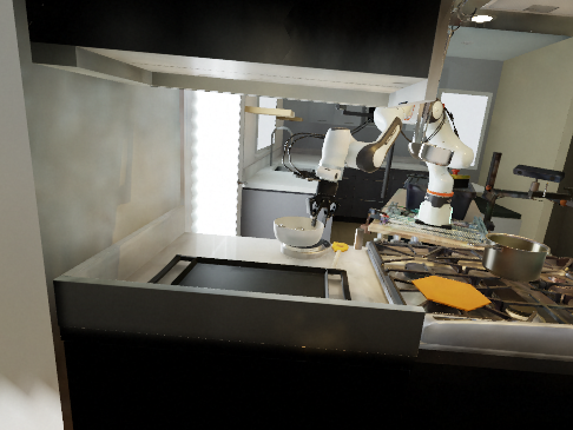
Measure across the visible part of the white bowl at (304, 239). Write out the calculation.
Physical size ≈ 16.7 cm
Edges: (273, 230), (323, 230)
Apparent size = 323 − 273 = 50 px
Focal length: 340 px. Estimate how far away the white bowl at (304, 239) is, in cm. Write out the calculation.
Distance = focal length × physical size ÷ apparent size = 340 × 16.7 ÷ 50 = 113.6 cm
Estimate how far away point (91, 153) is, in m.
0.752
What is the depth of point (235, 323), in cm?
68.4
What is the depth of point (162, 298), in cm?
67.3
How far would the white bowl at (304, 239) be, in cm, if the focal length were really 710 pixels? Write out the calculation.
Distance = focal length × physical size ÷ apparent size = 710 × 16.7 ÷ 50 = 237.1 cm
